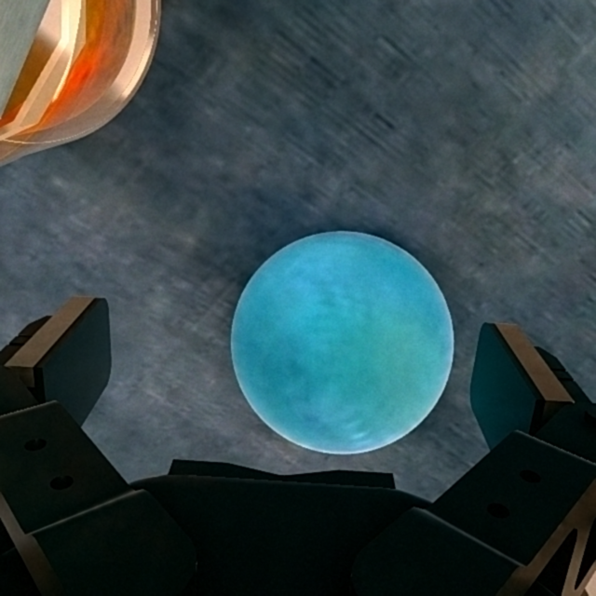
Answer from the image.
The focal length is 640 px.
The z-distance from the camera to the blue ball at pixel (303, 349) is 5.9 inches.
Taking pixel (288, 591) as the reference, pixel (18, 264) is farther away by 5.3 inches.
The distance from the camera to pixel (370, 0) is 6.9 inches.
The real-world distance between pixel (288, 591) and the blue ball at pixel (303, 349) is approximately 3.3 inches.
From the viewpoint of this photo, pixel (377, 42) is 7.1 inches away.
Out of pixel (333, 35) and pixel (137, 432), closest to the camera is pixel (333, 35).
